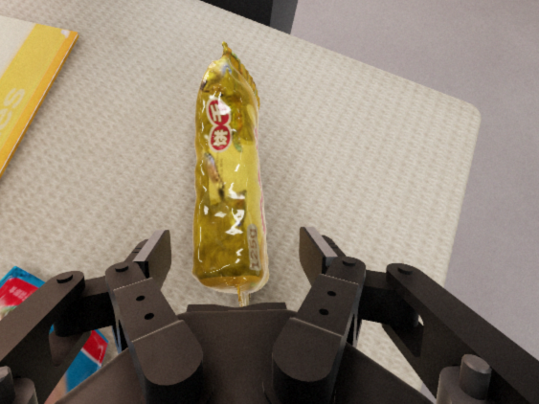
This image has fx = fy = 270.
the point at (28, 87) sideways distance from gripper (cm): left: 20.4
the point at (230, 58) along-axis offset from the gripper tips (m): 0.091
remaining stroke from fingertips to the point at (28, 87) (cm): 13.7
